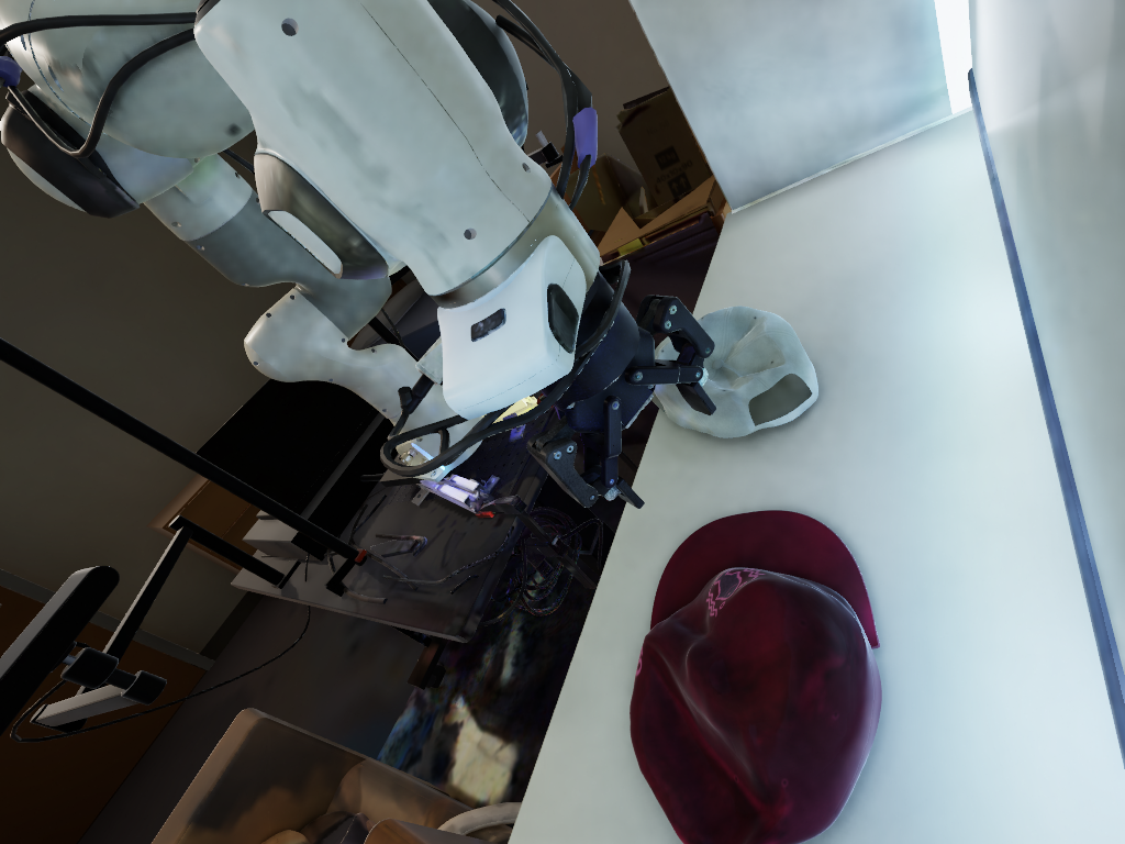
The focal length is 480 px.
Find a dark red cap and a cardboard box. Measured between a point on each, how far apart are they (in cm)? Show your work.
Dark red cap: at (763, 596), depth ~ 34.8 cm
Cardboard box: at (674, 155), depth ~ 130.5 cm
Offset across the image ~ 86.6 cm
Depth offset = 130.5 - 34.8 = 95.7 cm
Straight-line distance = sqrt(offset across the image**2 + depth offset**2) = sqrt(86.6**2 + 95.7**2) = 129.1 cm
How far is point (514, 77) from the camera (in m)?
0.285
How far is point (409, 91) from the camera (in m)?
0.180
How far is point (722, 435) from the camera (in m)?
0.578
